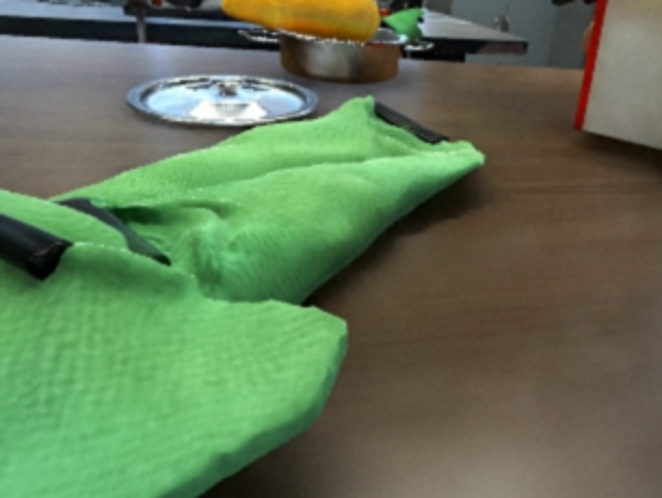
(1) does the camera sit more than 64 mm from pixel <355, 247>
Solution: Yes.
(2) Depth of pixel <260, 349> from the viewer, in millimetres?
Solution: 89 mm.
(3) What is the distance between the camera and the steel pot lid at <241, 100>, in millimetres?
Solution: 283 mm.
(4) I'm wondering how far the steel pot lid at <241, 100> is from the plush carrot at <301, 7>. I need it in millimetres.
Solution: 105 mm.
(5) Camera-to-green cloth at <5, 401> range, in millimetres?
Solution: 84 mm.
